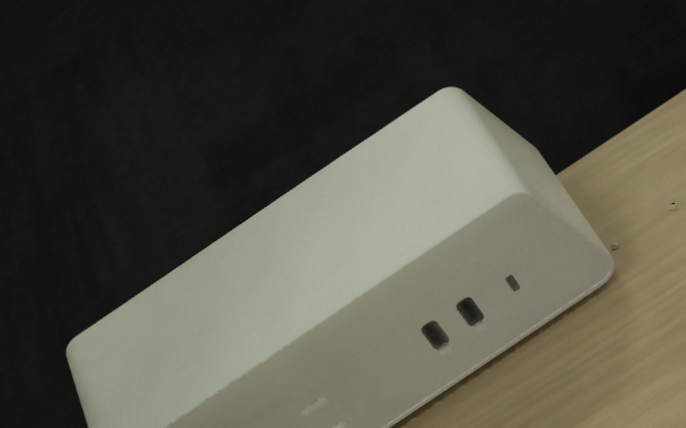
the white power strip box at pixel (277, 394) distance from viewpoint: 78.3 cm
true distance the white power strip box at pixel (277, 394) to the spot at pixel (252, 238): 6.6 cm
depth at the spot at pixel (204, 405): 77.8 cm
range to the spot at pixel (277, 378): 78.0 cm
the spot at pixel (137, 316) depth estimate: 82.9 cm
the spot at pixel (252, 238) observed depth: 82.4 cm
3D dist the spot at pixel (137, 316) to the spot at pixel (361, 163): 9.4 cm
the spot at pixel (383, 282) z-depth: 77.1 cm
